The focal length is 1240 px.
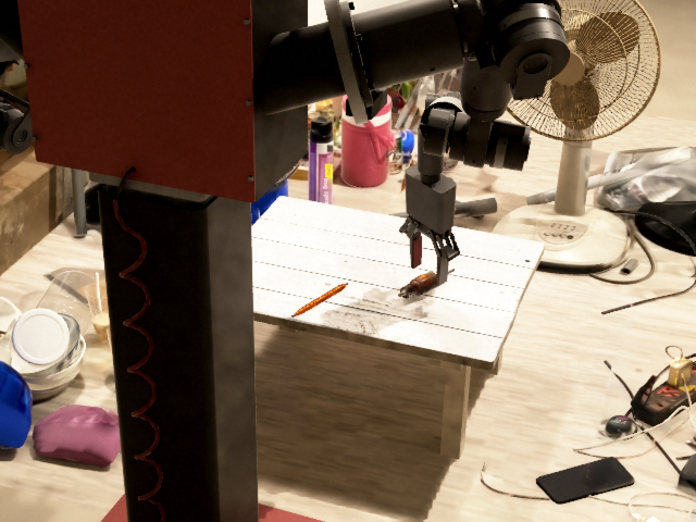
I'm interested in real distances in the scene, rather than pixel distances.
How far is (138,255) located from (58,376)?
3.136 feet

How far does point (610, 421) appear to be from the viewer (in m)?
2.453

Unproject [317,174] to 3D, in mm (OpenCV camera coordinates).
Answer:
(-77, -216, 3102)

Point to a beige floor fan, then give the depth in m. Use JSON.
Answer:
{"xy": [605, 239], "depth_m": 3.094}

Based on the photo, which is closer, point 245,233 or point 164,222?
point 164,222

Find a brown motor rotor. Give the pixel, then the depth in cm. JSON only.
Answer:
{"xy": [430, 282], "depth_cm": 234.1}

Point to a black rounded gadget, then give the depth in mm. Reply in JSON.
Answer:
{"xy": [618, 424], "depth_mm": 2441}

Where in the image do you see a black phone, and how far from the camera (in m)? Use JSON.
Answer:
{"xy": [573, 487], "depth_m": 2.298}

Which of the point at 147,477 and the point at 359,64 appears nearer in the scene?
the point at 359,64

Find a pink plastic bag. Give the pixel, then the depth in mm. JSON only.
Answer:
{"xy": [86, 433], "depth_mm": 2349}

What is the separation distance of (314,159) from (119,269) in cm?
147.2

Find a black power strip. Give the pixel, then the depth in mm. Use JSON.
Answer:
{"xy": [655, 404], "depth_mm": 2491}

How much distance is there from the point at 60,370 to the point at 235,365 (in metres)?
0.858

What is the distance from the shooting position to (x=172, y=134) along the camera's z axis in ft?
4.974

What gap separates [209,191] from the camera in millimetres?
1535

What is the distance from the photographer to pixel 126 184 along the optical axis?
5.179 feet

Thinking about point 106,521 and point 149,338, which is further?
point 106,521

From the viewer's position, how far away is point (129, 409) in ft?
5.791

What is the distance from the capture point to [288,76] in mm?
1455

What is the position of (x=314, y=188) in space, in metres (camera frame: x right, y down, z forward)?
(-0.083, -0.182, 3.122)

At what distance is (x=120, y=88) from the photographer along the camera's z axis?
4.966 feet

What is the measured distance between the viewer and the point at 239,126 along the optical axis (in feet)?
4.840

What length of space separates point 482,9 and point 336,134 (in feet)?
6.701
